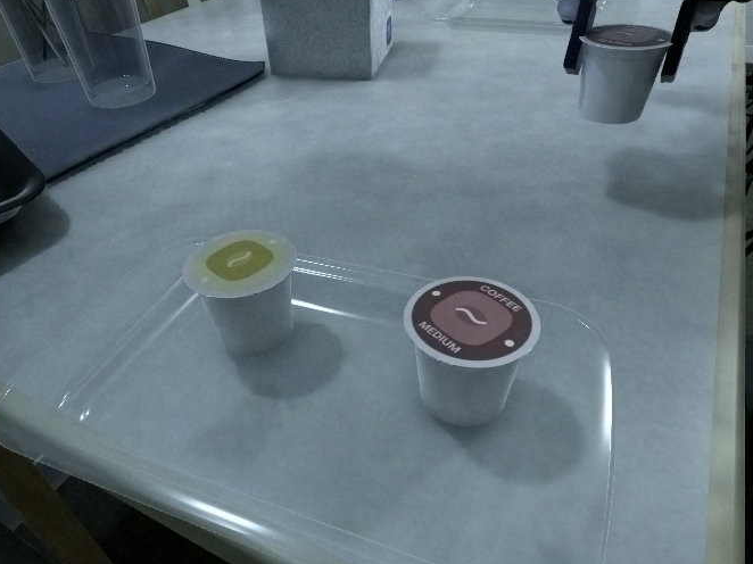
How long is the white coffee pod @ <610, 73>? Give it in cm.
roughly 5.8 cm

How much distance separates the camera from the white coffee pod @ <610, 73>? Give it in cm.
roughly 29.8 cm

